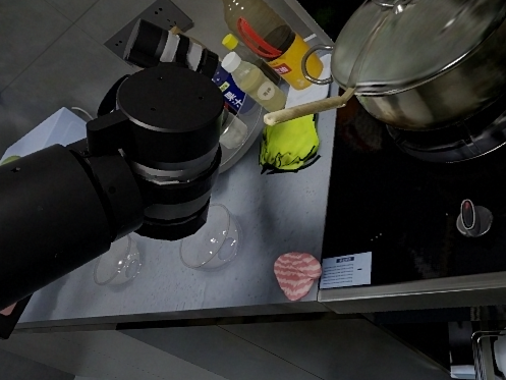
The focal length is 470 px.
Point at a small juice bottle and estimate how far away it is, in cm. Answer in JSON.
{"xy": [253, 74], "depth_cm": 96.4}
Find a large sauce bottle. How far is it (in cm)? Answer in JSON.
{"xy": [279, 47], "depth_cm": 92.5}
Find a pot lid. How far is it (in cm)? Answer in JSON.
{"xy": [426, 22], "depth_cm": 56.9}
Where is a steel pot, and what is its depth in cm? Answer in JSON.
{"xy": [479, 67], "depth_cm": 54.1}
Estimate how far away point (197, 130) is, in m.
0.395
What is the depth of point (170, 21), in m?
1.096
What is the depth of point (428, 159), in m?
0.678
